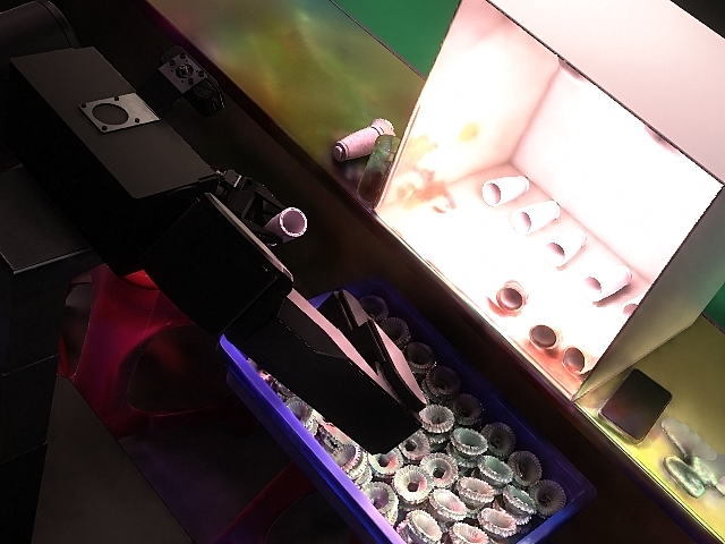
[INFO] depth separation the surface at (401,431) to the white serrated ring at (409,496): 1.0 feet.
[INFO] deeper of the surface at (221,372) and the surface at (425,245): The surface at (221,372).
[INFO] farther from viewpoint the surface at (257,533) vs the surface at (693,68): The surface at (257,533).
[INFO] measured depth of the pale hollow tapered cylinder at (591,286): 5.8 feet.
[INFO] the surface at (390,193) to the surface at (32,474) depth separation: 1.2 feet.
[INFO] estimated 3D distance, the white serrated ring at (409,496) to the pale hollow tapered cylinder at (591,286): 1.6 feet.
